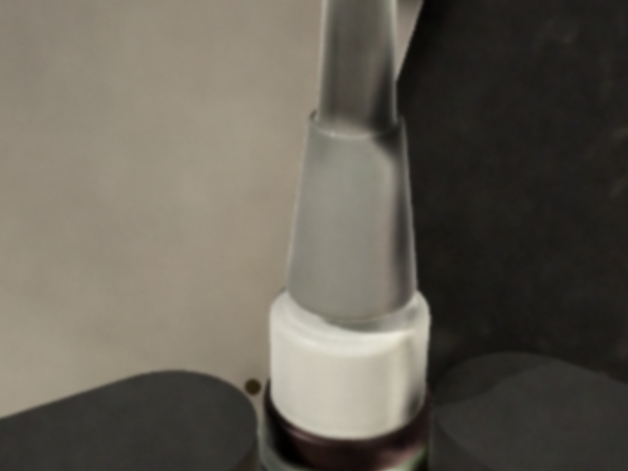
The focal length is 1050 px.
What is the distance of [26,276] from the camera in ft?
0.844

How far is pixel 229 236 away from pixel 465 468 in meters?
0.129

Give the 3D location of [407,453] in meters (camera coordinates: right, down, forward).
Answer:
(0.013, 0.030, 0.144)

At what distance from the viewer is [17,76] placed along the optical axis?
257mm

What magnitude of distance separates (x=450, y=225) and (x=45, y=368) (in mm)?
108

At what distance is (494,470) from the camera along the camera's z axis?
131 millimetres

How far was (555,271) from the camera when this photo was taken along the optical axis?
270 mm

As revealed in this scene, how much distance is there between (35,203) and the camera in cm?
25.7

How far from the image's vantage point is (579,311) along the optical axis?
27.0 centimetres

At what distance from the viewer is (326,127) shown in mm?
127

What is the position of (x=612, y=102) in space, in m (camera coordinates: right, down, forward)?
(0.075, -0.033, 0.269)

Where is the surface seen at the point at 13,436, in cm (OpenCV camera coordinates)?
(-4.0, 2.7, 13.7)

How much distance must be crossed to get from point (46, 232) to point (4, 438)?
126 millimetres

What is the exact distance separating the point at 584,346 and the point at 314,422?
5.82 inches

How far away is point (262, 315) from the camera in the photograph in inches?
10.04

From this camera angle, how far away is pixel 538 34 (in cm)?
26.9
